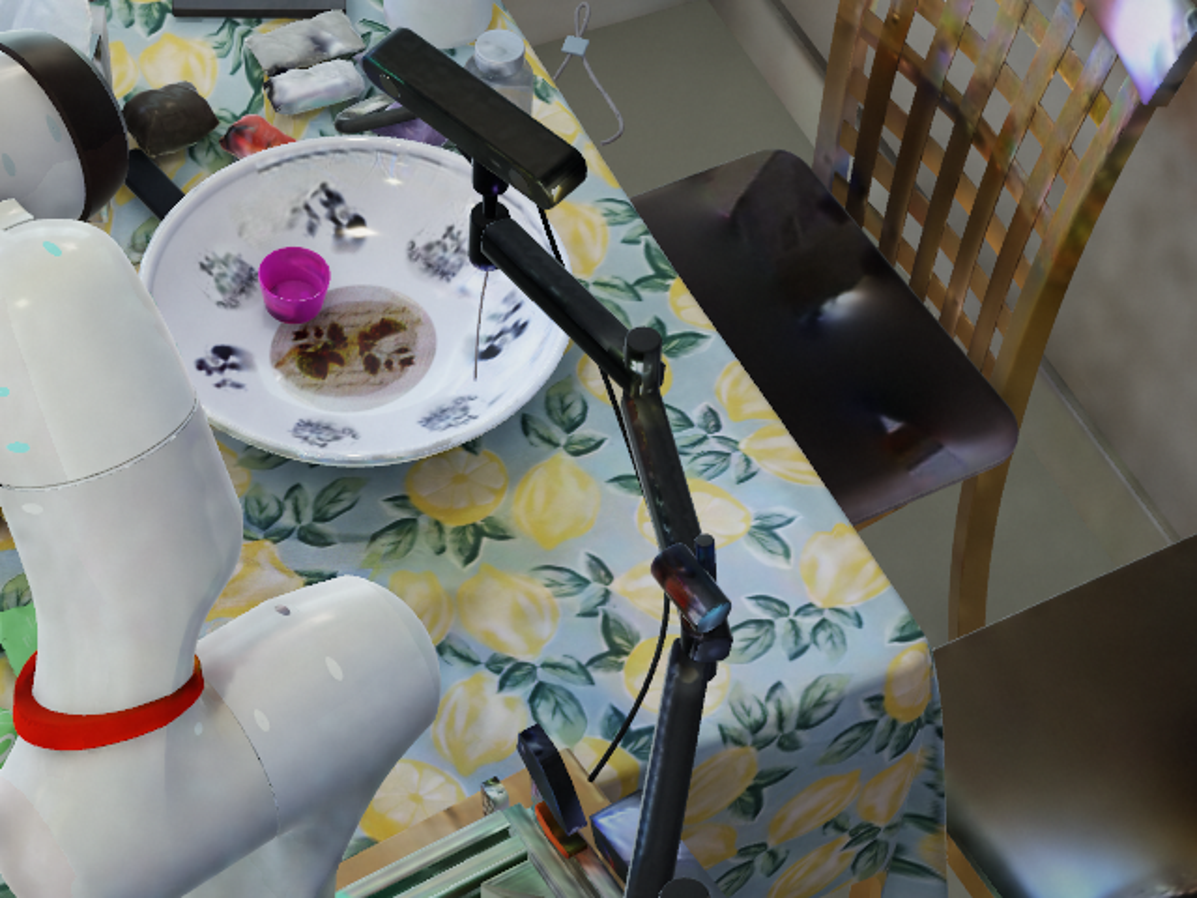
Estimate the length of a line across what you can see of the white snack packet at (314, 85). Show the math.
Actual size: about 7.9 cm
Opposite edges: (267, 98), (358, 74)
Size in pixels = sqrt((358 - 267)^2 + (98 - 74)^2) = 94 px
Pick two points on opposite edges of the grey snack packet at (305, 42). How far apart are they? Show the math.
Actual size: about 8.8 cm
Opposite edges: (256, 58), (352, 28)
Size in pixels = sqrt((352 - 256)^2 + (58 - 28)^2) = 101 px
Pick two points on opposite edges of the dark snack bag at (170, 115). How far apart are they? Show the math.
Actual size: about 6.6 cm
Opposite edges: (133, 138), (201, 97)
Size in pixels = sqrt((201 - 133)^2 + (138 - 97)^2) = 79 px
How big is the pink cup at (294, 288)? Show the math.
Actual size: about 6.2 cm
Opposite edges: (294, 246), (294, 323)
Size in pixels = 323 - 246 = 77 px
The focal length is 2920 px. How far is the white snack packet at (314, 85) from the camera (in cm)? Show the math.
Depth = focal length * actual size / size in pixels = 2920 * 7.9 / 94 = 245.4 cm
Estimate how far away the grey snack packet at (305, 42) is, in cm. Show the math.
Depth = focal length * actual size / size in pixels = 2920 * 8.8 / 101 = 254.4 cm
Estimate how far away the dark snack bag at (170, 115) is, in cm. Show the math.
Depth = focal length * actual size / size in pixels = 2920 * 6.6 / 79 = 243.9 cm
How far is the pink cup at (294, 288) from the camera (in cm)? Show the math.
Depth = focal length * actual size / size in pixels = 2920 * 6.2 / 77 = 235.1 cm
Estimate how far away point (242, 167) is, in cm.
233.0
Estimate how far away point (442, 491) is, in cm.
221.8
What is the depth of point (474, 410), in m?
2.228
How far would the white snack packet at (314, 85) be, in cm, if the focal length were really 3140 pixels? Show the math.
Depth = focal length * actual size / size in pixels = 3140 * 7.9 / 94 = 263.9 cm
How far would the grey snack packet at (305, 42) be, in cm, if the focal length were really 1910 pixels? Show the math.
Depth = focal length * actual size / size in pixels = 1910 * 8.8 / 101 = 166.4 cm
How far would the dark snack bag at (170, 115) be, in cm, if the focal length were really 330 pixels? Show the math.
Depth = focal length * actual size / size in pixels = 330 * 6.6 / 79 = 27.6 cm
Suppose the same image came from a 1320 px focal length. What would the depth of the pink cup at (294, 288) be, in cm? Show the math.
Depth = focal length * actual size / size in pixels = 1320 * 6.2 / 77 = 106.3 cm
